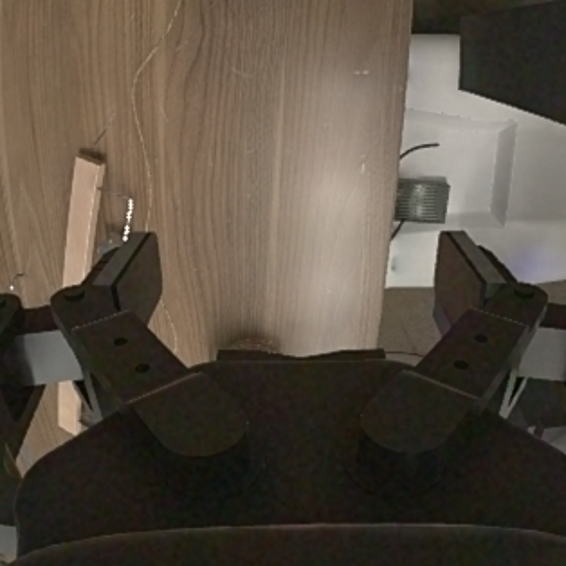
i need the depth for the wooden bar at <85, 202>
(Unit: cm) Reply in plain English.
Along the camera's viewing axis, the wooden bar at <85, 202> is 42.7 centimetres out.
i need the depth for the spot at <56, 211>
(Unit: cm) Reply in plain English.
Along the camera's viewing axis, the spot at <56, 211> is 45.5 centimetres out.
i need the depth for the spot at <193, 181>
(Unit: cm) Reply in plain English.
Along the camera's viewing axis, the spot at <193, 181> is 43.2 centimetres out.
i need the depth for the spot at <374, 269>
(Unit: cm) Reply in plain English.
Along the camera's viewing axis, the spot at <374, 269> is 46.1 centimetres out.
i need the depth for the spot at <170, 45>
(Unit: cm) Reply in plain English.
Along the camera's viewing axis, the spot at <170, 45> is 37.7 centimetres out.
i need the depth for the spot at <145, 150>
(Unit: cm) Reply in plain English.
Along the camera's viewing axis, the spot at <145, 150> is 41.8 centimetres out.
